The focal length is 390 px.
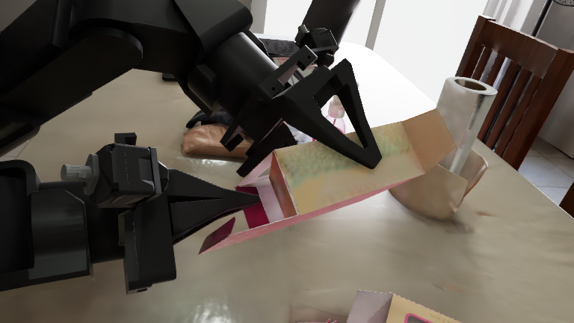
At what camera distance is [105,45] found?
27.5 cm

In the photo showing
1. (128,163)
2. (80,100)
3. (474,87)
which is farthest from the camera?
(474,87)

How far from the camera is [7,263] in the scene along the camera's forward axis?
21.8 centimetres

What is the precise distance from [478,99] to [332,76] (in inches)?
14.51

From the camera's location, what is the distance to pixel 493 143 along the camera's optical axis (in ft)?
3.71

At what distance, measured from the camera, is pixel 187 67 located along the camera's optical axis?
0.32 metres

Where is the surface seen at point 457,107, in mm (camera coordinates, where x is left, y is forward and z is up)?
(-248, 566, 79)

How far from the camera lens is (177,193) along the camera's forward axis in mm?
256

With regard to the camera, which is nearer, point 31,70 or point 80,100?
point 31,70

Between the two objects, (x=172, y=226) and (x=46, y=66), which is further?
(x=46, y=66)

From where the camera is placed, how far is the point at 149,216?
0.25 m

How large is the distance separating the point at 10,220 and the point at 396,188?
0.54 m

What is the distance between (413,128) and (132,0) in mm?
232

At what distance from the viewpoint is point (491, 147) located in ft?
3.73

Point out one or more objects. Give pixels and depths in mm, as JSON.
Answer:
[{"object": "open box", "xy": [297, 178], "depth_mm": 258}]

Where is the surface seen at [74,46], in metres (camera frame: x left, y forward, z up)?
(0.150, 0.274, 0.081)

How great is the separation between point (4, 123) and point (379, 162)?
1.070 feet

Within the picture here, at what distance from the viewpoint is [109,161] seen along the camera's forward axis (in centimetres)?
17.7
